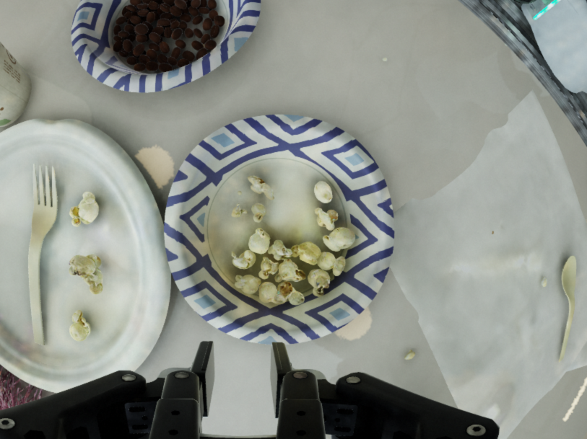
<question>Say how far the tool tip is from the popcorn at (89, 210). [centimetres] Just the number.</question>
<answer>14.6</answer>
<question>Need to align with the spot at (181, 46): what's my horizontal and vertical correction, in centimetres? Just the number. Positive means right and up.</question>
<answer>[-5.1, 20.3]</answer>
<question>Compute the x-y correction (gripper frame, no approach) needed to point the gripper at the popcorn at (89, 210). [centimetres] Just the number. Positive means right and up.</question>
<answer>[-11.1, 7.3]</answer>
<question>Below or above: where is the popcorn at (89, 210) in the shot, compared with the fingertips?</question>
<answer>above</answer>
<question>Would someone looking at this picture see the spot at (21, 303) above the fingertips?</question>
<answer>yes</answer>
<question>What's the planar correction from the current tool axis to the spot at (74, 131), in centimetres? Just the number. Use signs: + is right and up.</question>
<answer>[-12.4, 13.0]</answer>
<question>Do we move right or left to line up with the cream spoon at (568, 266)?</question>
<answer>right</answer>
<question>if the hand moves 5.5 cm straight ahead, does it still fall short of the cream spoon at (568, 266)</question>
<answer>yes</answer>
